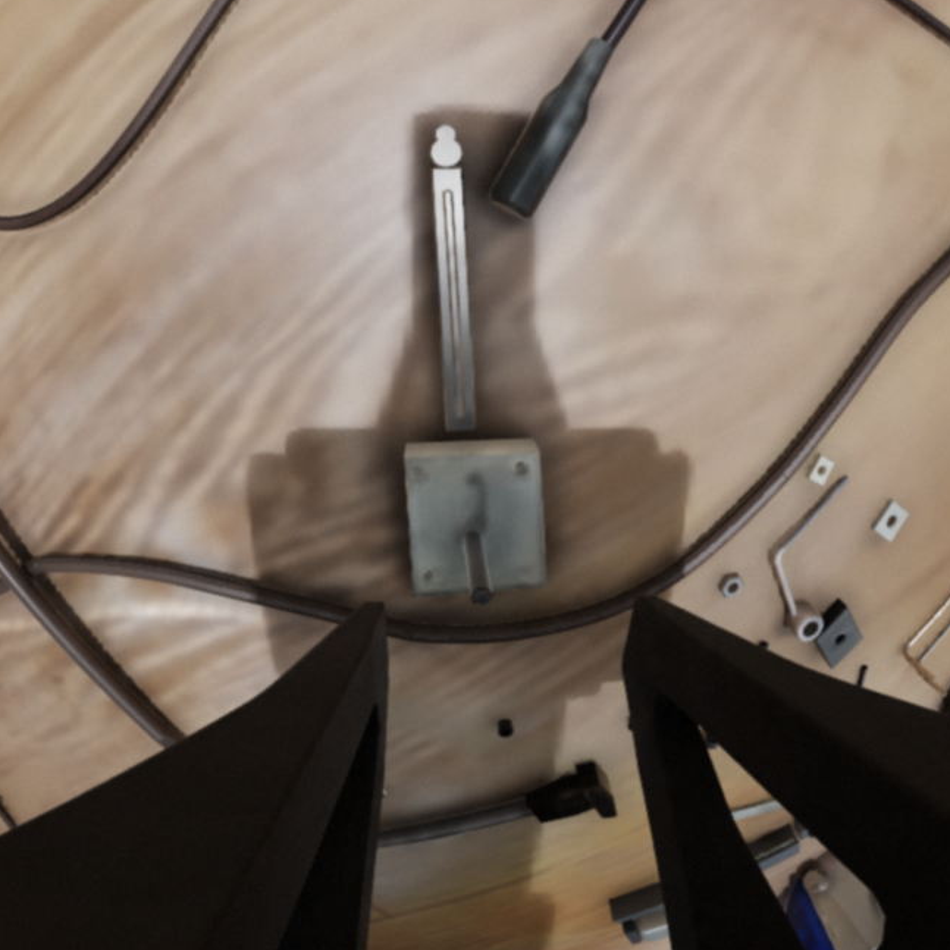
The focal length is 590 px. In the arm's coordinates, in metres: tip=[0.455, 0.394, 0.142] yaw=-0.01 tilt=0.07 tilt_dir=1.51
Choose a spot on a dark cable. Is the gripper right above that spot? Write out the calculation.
Dark cable: at (150, 106)
Going straight down, the gripper lands at: (488, 509)
Gap right in the image ≈ -0.074 m
Gap up in the image ≈ 0.090 m
Image right, in the arm's axes = (cos(yaw), sin(yaw)) = (cos(-0.01), sin(-0.01)) = (1.000, -0.010)
Image up, in the arm's axes = (-sin(yaw), cos(yaw)) = (0.010, 1.000)
Move = gap right × image right + gap up × image up = -0.074 × (1.000, -0.010) + 0.090 × (0.010, 1.000) = (-0.073, 0.091) m
New position = tip + move = (0.455, 0.394) + (-0.073, 0.091) = (0.382, 0.485) m
Length of the move = √((-0.073)² + 0.091²) = 0.117 m
Lined up (within 0.02 m)? 0.117 ≥ 0.02, so no
